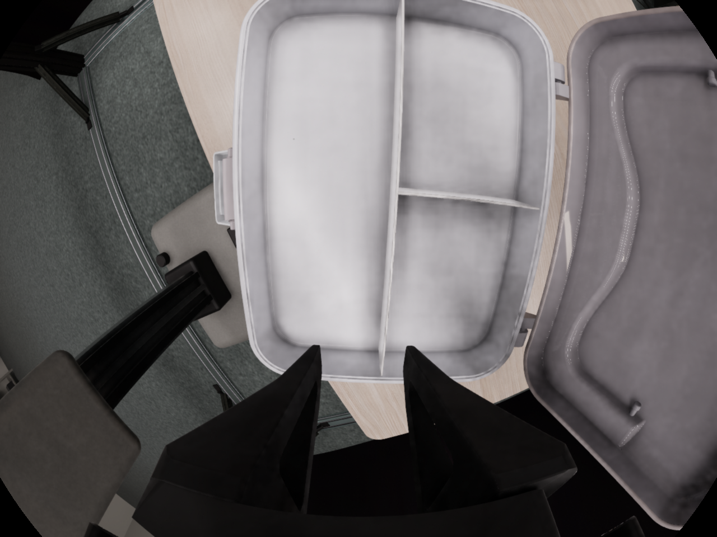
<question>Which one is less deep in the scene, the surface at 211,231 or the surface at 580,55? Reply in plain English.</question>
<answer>The surface at 580,55 is closest.</answer>
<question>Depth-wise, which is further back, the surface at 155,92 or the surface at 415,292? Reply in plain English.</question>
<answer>That's the surface at 155,92.</answer>
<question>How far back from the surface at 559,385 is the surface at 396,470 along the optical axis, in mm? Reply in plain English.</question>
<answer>The surface at 396,470 is 926 millimeters farther back.</answer>
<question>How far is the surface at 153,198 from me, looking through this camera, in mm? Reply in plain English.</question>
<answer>It's roughly 863 millimeters from the lens.</answer>
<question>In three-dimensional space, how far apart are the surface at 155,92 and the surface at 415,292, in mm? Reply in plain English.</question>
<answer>Straight line: 1163 millimeters.</answer>
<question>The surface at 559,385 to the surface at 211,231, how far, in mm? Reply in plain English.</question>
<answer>I'd say 795 millimeters.</answer>
